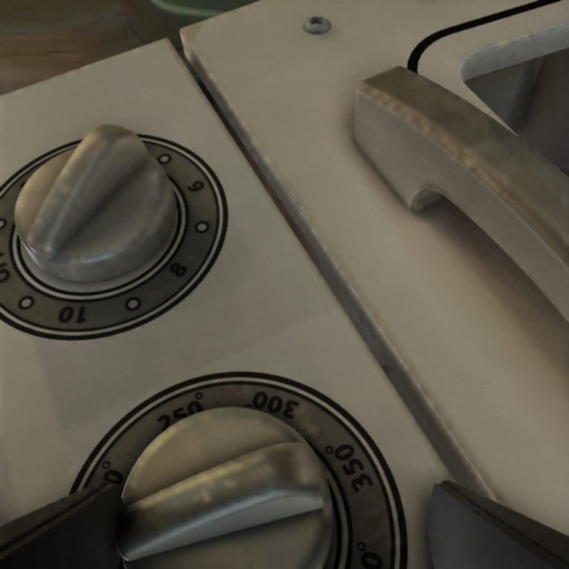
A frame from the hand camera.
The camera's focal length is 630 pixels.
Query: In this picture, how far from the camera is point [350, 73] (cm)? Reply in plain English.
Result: Seen from the camera, point [350, 73] lies at a depth of 16.6 cm.
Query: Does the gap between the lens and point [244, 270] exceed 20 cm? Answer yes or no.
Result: no
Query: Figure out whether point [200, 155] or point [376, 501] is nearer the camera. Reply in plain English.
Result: Checking point [376, 501] against point [200, 155], the one with less depth is point [376, 501].
